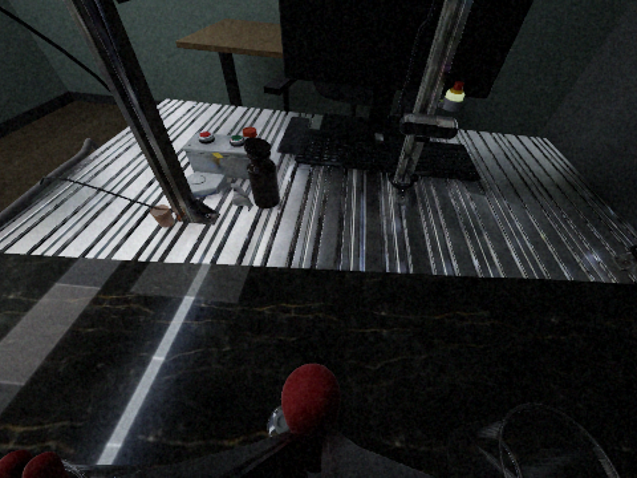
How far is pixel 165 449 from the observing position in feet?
0.881

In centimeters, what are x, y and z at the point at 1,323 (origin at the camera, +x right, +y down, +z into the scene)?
(-40.0, 10.8, 35.8)

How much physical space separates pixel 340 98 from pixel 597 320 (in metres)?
1.343

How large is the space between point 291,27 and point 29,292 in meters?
0.692

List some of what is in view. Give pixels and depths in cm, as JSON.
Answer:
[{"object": "red topped dropper", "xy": [304, 405], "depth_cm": 5.6}, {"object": "keyboard", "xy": [316, 149], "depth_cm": 61.8}, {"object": "dark brown bottle", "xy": [264, 179], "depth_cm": 45.3}]

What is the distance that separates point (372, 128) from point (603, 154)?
60.1 cm

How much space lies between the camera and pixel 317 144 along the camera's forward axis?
635 mm

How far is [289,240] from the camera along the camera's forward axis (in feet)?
1.484

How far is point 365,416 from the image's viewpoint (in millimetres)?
281

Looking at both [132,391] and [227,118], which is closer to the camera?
[132,391]

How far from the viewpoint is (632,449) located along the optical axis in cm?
25.2

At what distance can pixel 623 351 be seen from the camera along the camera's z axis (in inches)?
12.59

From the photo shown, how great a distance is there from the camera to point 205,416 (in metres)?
0.286

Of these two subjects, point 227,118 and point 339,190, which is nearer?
point 339,190

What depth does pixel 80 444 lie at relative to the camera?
0.899 feet

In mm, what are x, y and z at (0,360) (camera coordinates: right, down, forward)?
(-368, 143, 328)

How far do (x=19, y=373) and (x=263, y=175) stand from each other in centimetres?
38.4

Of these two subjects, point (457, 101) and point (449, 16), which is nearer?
point (449, 16)
